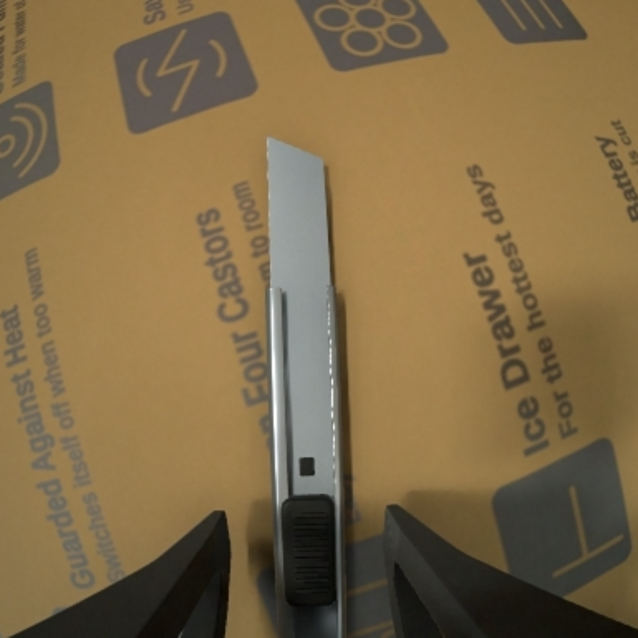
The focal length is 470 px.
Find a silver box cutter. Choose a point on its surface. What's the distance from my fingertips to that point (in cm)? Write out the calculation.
Where the fingertips would meet: pixel (306, 528), depth: about 10.9 cm
Silver box cutter: pixel (299, 526), depth: about 11.1 cm
Ahead = object depth - fingertip depth = 11.1 - 10.9 = 0.2 cm
Right of the fingertips: about -0.2 cm
Down from the fingertips: about 0.0 cm
Total distance = sqrt(ahead^2 + right^2 + down^2) = sqrt(0.2^2 + (-0.2)^2 + 0.0^2) = 0.3 cm
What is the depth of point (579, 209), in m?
0.13
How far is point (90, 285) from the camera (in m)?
0.13
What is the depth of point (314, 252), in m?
0.13
